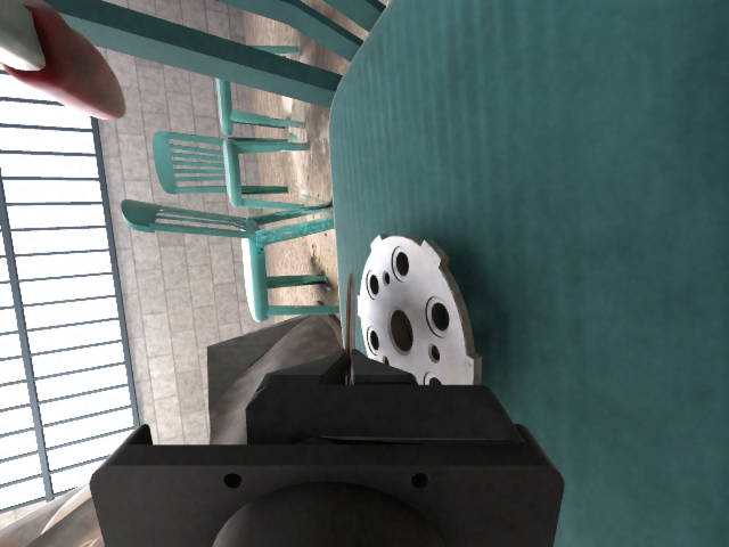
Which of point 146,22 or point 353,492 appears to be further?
point 146,22

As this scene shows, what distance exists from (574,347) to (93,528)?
2.499ft

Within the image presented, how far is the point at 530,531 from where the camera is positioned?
0.07 m

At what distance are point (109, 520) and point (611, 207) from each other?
16.8 cm

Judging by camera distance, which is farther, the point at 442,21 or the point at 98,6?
the point at 98,6

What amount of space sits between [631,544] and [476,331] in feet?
0.32

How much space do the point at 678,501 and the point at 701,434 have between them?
2.6cm

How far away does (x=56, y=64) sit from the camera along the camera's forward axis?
0.10 m

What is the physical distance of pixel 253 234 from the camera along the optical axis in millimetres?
1162

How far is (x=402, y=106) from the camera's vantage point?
0.735ft

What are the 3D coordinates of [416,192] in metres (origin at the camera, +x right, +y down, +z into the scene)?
(0.035, -0.055, 0.221)

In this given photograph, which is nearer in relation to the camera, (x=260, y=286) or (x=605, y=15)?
(x=605, y=15)

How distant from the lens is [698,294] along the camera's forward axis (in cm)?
9.8

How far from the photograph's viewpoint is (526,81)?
139 millimetres

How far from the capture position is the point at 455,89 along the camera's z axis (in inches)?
7.00

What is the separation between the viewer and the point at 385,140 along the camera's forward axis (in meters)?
0.25

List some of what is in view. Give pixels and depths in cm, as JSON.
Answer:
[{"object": "green chair", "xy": [259, 293], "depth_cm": 122.6}, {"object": "red handled wire brush", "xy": [63, 62], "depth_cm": 10.7}]

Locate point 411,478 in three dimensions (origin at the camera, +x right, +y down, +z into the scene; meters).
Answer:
(0.010, 0.044, 0.070)
